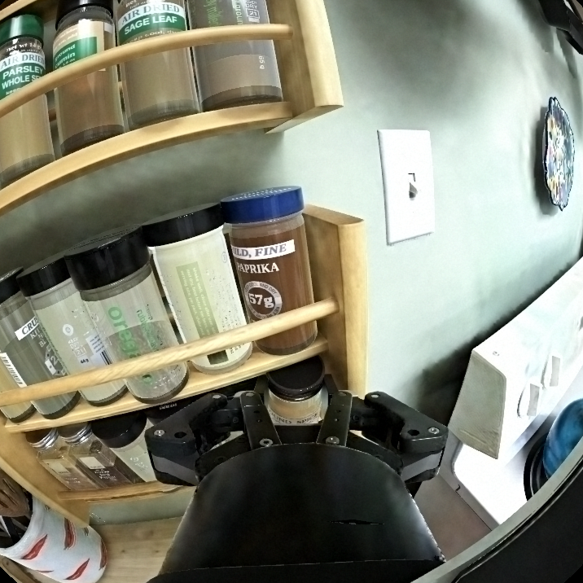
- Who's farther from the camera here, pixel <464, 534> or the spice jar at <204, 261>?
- pixel <464, 534>
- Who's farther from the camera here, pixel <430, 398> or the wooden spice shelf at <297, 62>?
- pixel <430, 398>
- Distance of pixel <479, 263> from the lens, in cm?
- approximately 34.3 centimetres
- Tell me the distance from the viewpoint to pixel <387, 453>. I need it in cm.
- approximately 9.4 centimetres
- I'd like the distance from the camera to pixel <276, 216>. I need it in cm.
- approximately 14.4 centimetres
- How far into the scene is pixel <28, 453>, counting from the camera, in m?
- approximately 0.139 metres
